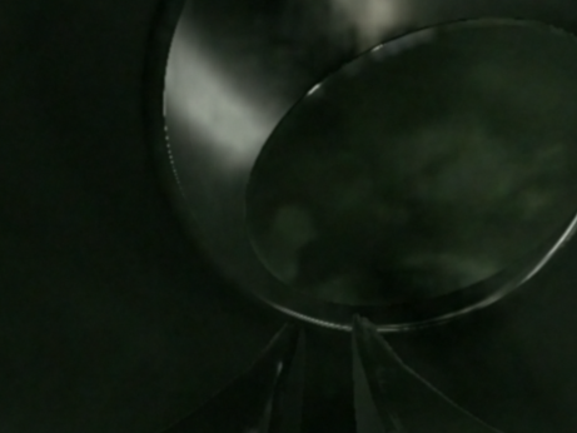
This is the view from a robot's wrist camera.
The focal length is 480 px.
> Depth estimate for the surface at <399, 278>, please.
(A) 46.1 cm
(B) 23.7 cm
(B) 23.7 cm
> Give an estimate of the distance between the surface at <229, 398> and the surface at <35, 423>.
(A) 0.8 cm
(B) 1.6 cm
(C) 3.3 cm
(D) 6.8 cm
(D) 6.8 cm
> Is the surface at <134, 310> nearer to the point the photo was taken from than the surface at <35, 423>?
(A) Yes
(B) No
(B) No
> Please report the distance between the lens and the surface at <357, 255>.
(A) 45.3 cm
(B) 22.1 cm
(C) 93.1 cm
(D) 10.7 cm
(B) 22.1 cm
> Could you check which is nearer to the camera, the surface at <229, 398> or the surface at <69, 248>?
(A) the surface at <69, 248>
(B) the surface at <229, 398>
(B) the surface at <229, 398>
